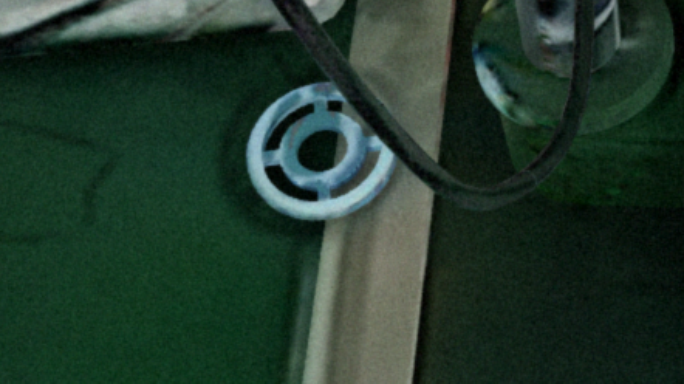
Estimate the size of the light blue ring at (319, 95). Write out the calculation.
Physical size ≈ 4.1 cm
Opposite edges: (265, 201), (356, 122)
Size in pixels = √((356 − 265)² + (201 − 122)²) = 121 px
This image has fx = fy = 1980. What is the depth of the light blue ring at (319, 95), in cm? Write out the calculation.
Depth = focal length × physical size ÷ size in pixels = 1980 × 4.1 ÷ 121 = 67.1 cm
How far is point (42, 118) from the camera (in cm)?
70.8
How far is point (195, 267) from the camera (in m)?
0.66
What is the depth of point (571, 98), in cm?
47.1
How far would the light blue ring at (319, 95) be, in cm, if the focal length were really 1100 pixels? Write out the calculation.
Depth = focal length × physical size ÷ size in pixels = 1100 × 4.1 ÷ 121 = 37.3 cm
